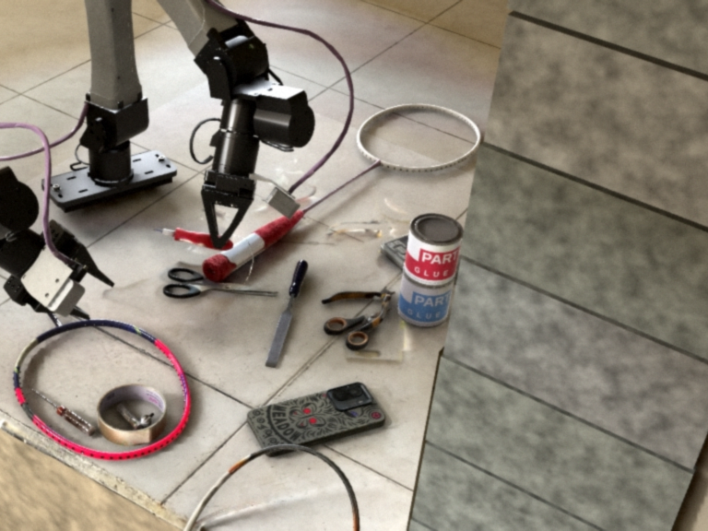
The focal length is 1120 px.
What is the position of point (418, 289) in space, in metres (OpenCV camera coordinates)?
(0.089, 0.032, 1.522)

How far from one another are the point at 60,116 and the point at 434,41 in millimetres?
798

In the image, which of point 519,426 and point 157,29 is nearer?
point 519,426

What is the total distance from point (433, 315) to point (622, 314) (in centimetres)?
76.0

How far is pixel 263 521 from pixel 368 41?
1267mm

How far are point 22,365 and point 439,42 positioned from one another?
121.3 centimetres

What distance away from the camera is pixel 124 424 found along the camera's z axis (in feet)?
4.463

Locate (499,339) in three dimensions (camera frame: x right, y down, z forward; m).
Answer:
(0.113, 0.058, 0.866)

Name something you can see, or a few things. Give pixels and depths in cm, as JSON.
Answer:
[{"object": "grey phone", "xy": [273, 420], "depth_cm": 137.0}, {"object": "red handled screwdriver", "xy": [196, 240], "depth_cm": 150.3}, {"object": "black handled scissors", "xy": [197, 281], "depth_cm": 159.1}, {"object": "metal file", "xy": [279, 342], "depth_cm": 149.9}, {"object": "masking tape roll", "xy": [136, 390], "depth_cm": 138.7}]

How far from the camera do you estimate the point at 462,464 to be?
0.956m

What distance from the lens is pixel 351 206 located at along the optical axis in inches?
70.28

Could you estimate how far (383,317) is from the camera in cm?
154.7

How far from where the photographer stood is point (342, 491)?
130.4cm

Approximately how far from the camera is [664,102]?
2.295 feet

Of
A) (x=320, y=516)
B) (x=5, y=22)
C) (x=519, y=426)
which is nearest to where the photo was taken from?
(x=519, y=426)

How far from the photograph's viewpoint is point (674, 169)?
28.25 inches

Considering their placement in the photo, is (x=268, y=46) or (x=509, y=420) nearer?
(x=509, y=420)

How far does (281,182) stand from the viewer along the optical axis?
5.986 feet
